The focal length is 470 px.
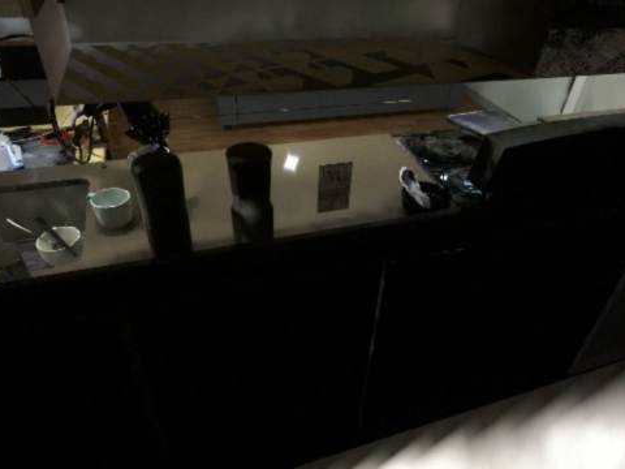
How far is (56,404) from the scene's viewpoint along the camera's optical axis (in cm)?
112.5

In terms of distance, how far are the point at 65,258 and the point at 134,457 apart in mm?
585

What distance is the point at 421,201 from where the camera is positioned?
1263 mm

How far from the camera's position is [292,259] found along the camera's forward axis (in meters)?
1.07

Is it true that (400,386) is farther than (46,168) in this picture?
Yes

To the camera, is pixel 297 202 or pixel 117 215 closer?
pixel 117 215

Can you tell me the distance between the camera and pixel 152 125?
118.5 centimetres

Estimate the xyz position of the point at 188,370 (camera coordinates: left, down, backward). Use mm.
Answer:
(312, 345, -1210)

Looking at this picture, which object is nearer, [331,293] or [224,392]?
[331,293]

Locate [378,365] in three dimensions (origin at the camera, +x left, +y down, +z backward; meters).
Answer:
(-0.207, 0.408, -1.445)

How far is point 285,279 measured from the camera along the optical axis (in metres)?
1.09

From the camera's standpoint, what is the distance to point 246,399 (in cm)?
136.2

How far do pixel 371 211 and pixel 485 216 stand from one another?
30.9 cm

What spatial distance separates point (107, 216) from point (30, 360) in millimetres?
357

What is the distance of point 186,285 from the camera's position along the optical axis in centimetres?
102.1

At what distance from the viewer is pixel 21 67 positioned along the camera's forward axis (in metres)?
2.18

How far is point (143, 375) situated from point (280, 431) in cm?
48.1
